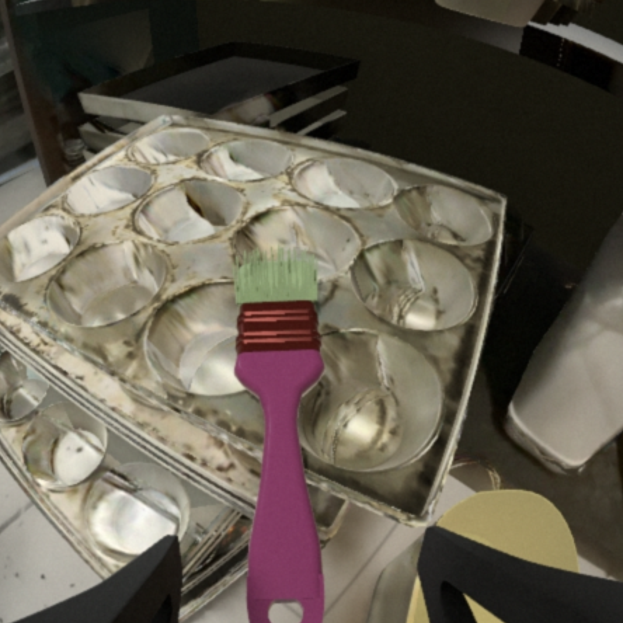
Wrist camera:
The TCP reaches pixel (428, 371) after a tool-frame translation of seven centimetres to the right, one centimetre up and ten centimetres forward.
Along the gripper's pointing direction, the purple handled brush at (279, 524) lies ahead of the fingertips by four centimetres.
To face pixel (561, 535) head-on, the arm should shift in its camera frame down.
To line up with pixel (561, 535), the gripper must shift right.
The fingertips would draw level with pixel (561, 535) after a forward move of eleven centimetres.
